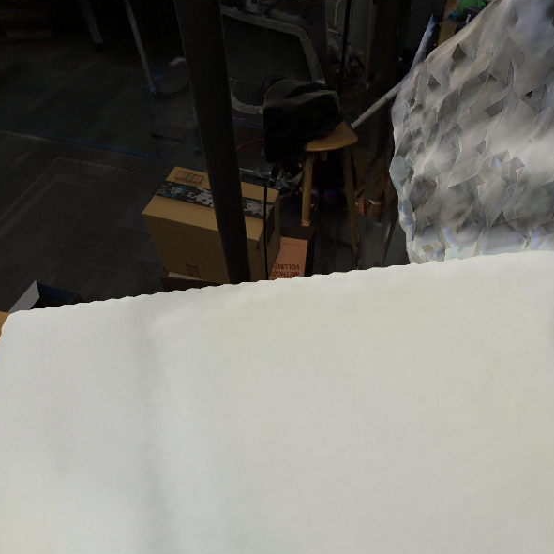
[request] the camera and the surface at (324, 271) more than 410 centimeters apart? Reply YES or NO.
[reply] NO
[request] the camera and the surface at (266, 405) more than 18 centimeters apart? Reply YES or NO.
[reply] NO
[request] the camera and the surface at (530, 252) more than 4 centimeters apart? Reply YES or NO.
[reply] YES
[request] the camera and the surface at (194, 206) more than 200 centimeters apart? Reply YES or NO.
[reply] NO
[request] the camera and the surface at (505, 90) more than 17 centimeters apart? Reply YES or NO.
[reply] NO
